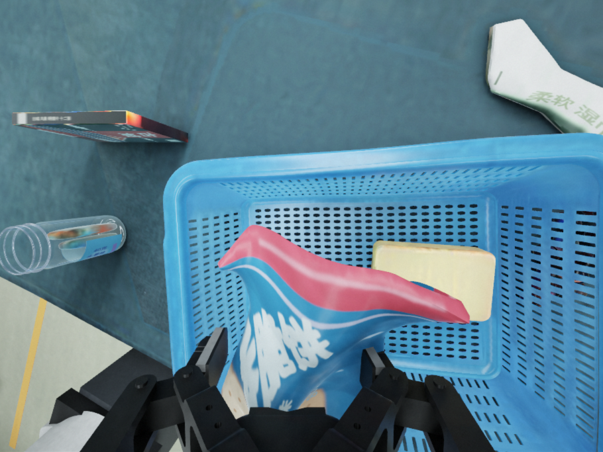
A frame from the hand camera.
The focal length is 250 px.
Input: the thin flat box at (83, 129) less than 160 mm from the end effector fingertips
Output: no
Input: In a straight line, how far is the clear jar at (62, 241) from the fingertips?
Output: about 270 mm
